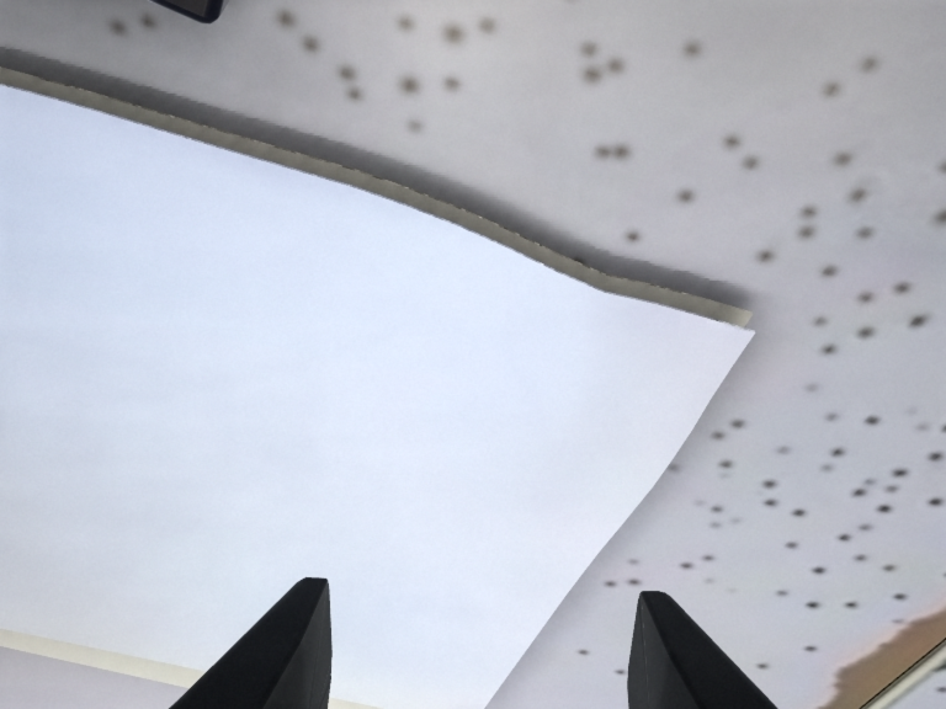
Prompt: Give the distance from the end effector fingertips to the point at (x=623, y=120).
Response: roughly 7.0cm

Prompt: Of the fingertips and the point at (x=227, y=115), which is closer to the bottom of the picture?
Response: the fingertips

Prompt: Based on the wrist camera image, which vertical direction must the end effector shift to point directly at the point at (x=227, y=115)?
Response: up

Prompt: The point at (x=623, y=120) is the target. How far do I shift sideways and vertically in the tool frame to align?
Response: right: 1.9cm, up: 4.5cm

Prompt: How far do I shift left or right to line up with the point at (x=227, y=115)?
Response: left: 3.7cm

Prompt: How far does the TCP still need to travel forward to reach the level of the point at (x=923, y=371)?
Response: roughly 5.8cm

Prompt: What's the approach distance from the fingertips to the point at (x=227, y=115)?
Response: roughly 5.6cm

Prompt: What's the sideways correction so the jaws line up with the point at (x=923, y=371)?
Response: right: 7.1cm

